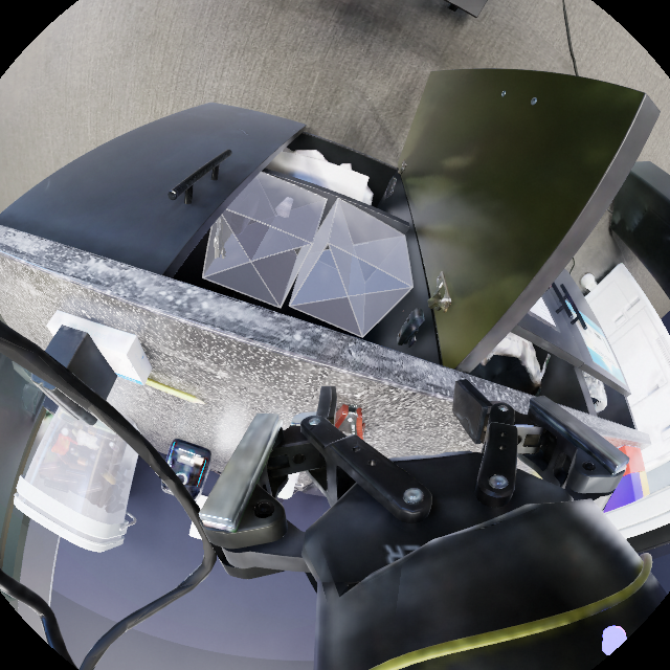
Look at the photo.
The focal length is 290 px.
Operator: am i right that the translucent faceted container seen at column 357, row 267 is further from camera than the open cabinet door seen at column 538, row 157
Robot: Yes
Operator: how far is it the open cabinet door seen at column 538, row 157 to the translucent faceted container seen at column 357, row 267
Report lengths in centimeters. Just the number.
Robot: 35.9
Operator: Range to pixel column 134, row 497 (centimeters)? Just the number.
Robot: 51.8
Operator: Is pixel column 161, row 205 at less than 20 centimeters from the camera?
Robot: No
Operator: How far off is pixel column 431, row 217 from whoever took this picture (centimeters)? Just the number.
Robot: 40.9
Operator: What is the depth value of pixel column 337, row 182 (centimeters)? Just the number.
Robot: 71.6
